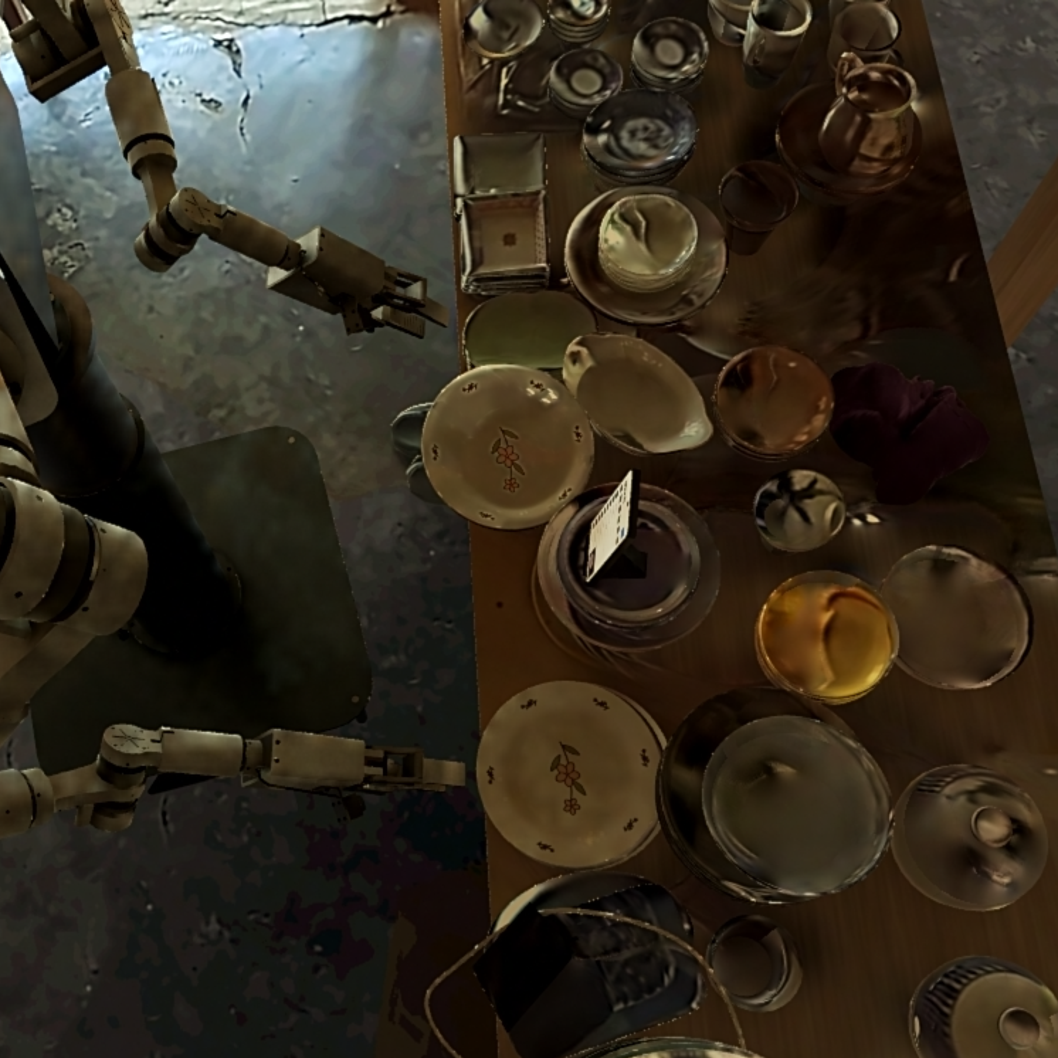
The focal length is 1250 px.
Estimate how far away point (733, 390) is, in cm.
144.3
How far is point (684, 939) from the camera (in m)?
1.188
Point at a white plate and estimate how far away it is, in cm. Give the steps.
Pixel: (576, 760)
Edge pixels: (568, 680), (568, 866)
Span in pixels = 866 - 680 = 186 px
Actual span ≈ 19.3 cm
Depth = focal length × actual span / span in pixels = 1250 × 19.3 / 186 = 129.7 cm
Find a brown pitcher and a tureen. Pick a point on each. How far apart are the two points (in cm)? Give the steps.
Brown pitcher: pixel (874, 94), depth ≈ 147.1 cm
Tureen: pixel (979, 838), depth ≈ 119.0 cm
Difference in the image plane ≈ 80.8 cm
Depth difference = 147.1 - 119.0 = 28.1 cm
Straight-line distance = √(difference in the image plane² + depth difference²) = √(80.8² + 28.1²) = 85.5 cm
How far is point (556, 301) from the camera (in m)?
1.530
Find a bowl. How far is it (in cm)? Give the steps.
Pixel: (663, 233)
Edge pixels: (599, 235), (698, 235)
Span in pixels = 698 - 599 = 99 px
Actual span ≈ 11.4 cm
Depth = focal length × actual span / span in pixels = 1250 × 11.4 / 99 = 143.9 cm
